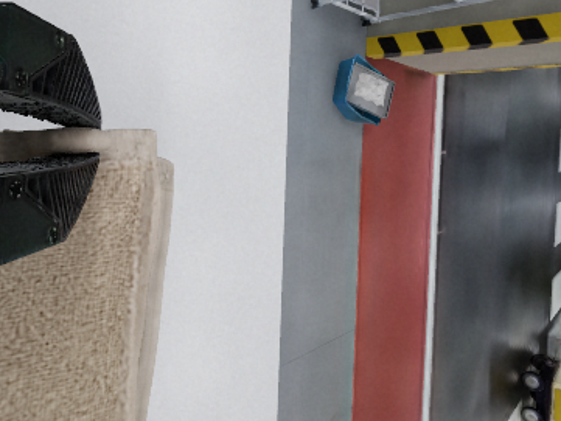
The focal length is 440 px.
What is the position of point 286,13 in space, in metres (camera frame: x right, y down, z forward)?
(0.006, -0.208, 0.442)

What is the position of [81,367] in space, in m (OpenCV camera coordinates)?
(-0.097, 0.075, 0.225)

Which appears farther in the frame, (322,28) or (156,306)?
(322,28)

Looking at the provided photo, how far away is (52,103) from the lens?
13.7 centimetres

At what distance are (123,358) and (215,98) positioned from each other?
0.767ft

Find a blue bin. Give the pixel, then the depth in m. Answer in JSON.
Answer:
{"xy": [364, 103], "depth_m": 1.903}

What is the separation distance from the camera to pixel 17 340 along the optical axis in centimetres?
20.7

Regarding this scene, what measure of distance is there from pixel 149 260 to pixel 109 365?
55 millimetres

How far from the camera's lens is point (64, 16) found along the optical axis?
28.6 cm

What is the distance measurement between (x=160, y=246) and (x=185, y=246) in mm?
141

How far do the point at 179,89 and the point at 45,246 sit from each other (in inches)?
9.78

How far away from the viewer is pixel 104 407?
23.8cm

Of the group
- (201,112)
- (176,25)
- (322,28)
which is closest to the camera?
(176,25)

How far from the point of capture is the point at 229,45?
0.39m

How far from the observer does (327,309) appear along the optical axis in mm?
2034

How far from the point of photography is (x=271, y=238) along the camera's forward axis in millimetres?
476

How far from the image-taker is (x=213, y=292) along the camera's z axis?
42.7 centimetres

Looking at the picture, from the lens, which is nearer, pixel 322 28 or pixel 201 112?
pixel 201 112
